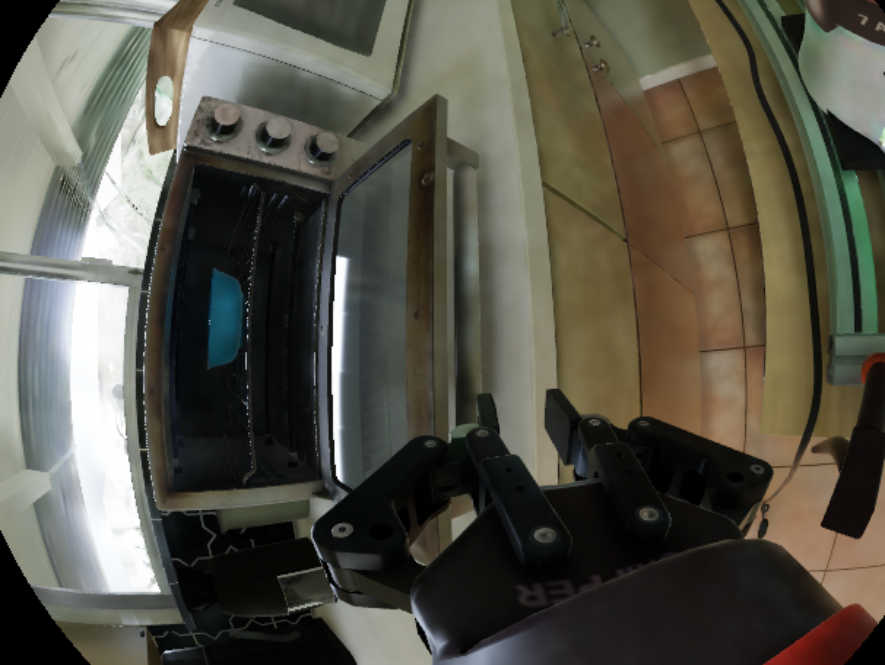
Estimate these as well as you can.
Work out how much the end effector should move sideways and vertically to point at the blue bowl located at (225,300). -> Left 26.6 centimetres, up 3.5 centimetres.
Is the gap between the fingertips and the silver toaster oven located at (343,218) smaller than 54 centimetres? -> Yes.
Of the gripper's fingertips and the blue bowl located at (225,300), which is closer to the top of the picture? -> The blue bowl located at (225,300).
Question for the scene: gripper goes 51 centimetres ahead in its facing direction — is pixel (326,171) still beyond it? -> No.
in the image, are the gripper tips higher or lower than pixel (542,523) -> Higher.
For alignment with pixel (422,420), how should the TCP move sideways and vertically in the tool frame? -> Left 5.0 centimetres, down 2.7 centimetres.
